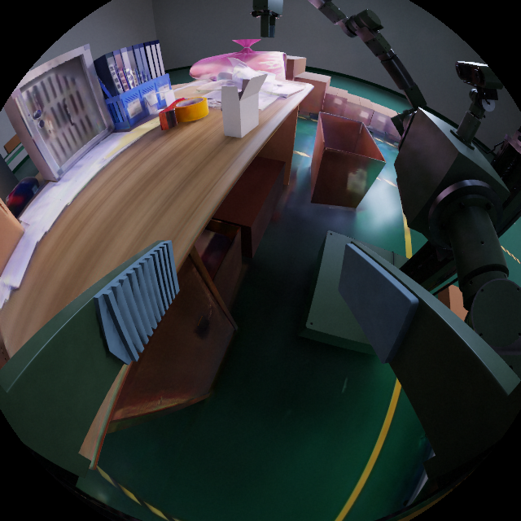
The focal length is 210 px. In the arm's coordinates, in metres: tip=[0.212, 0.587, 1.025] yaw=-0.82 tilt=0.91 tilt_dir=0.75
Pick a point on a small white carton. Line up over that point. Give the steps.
Small white carton: pixel (232, 102)
Going straight down, the gripper lands at: (258, 360)
Error right in the image ≈ -0.058 m
Error up in the image ≈ 0.435 m
Image right, in the arm's axes = (cos(yaw), sin(yaw)) = (cos(-0.82), sin(-0.82)) = (0.682, -0.731)
Image up, in the arm's axes = (-sin(yaw), cos(yaw)) = (0.731, 0.682)
Move = error right · image right + error up · image up = -0.058 · (0.682, -0.731) + 0.435 · (0.731, 0.682) = (0.278, 0.339) m
Target = tip + move = (0.212, 0.587) + (0.278, 0.339) = (0.490, 0.926) m
Distance to move = √(0.278² + 0.339²) = 0.438 m
Lined up before the move (within 0.02 m)? 0.438 ≥ 0.02, so no
